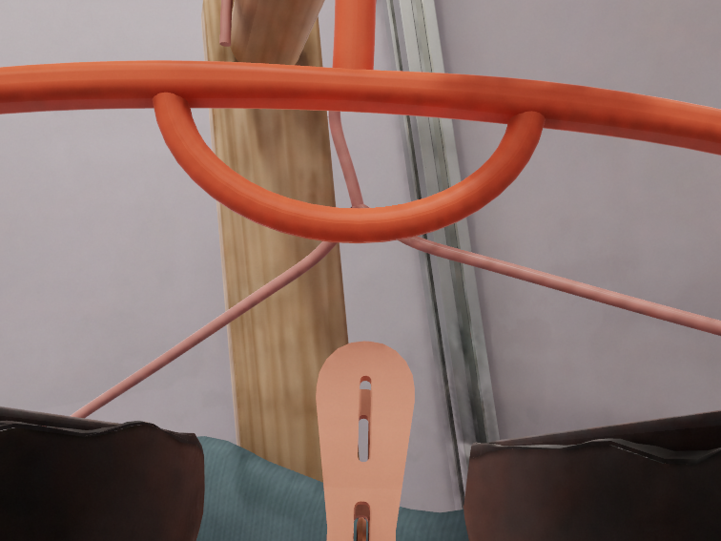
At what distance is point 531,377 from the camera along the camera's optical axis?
0.402 metres

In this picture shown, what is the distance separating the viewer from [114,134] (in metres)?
0.441

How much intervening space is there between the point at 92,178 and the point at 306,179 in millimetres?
261

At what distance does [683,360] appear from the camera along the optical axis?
286mm

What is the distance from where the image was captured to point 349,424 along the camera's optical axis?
4.02 inches

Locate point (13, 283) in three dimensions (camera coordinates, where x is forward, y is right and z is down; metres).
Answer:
(0.409, -0.236, 0.009)

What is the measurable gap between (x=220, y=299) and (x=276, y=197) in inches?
14.72

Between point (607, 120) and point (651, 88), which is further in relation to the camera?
point (651, 88)

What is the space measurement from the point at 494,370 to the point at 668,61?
0.243m

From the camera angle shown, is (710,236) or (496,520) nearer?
(496,520)

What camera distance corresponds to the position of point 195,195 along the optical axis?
0.457 metres

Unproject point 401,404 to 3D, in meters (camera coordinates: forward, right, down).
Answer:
(0.103, 0.007, 0.023)

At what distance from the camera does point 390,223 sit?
0.311ft

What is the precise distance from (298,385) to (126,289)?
0.822 ft

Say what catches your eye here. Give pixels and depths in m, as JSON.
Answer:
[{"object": "pink clothes peg", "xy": [354, 494], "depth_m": 0.098}, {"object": "orange hanger", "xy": [248, 90], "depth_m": 0.096}, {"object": "pink hanger", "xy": [651, 309], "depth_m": 0.152}]

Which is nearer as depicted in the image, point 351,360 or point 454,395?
point 351,360

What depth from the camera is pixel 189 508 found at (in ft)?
0.244

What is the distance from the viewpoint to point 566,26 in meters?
0.334
